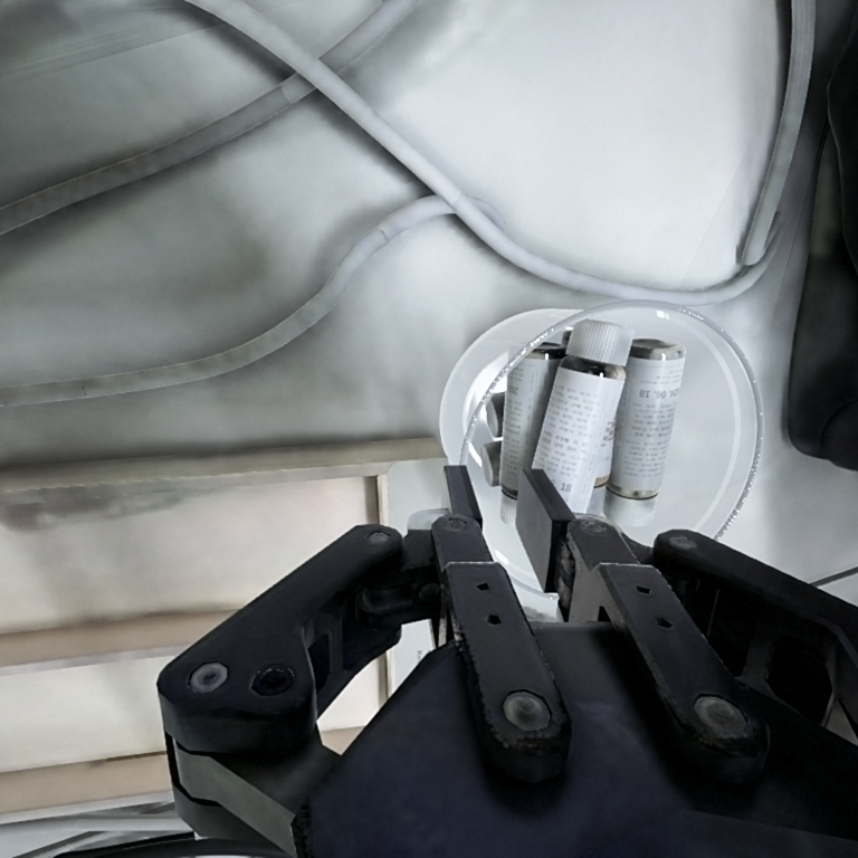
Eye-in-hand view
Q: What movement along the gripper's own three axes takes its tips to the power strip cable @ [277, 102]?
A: My fingers reach the power strip cable @ [277, 102] once I move 74 mm left, 126 mm up and 65 mm forward.
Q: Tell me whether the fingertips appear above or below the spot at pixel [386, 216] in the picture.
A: In the picture, the fingertips are below the spot at pixel [386, 216].
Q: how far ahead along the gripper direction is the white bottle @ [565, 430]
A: Measured along the approach axis, the fingertips are short of the white bottle @ [565, 430] by 25 mm.
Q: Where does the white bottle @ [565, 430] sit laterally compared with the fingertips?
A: I need to move sideways to line up with the white bottle @ [565, 430], and the move is 31 mm right.
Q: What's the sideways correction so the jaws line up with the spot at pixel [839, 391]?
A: The lateral offset of the spot at pixel [839, 391] from the gripper fingertips is 190 mm right.
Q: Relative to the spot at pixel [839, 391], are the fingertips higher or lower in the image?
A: In the image, the fingertips appear lower than the spot at pixel [839, 391].
